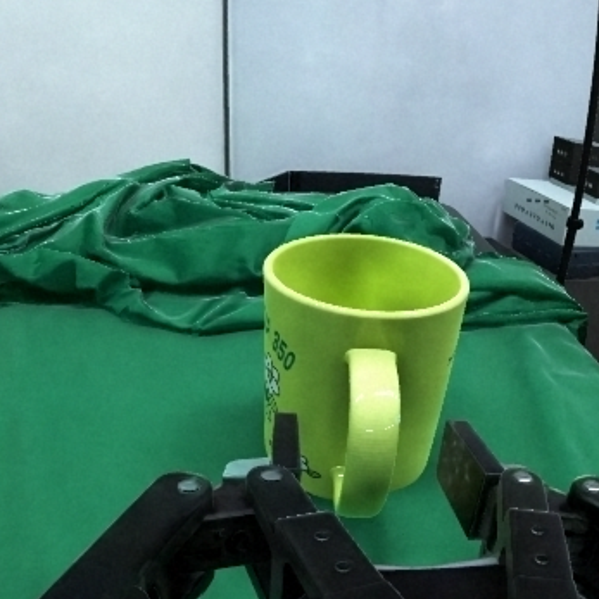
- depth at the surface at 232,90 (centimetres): 135
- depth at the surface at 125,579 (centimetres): 8
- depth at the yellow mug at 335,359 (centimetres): 19
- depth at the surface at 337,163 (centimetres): 150
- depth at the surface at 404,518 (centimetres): 21
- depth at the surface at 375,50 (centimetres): 137
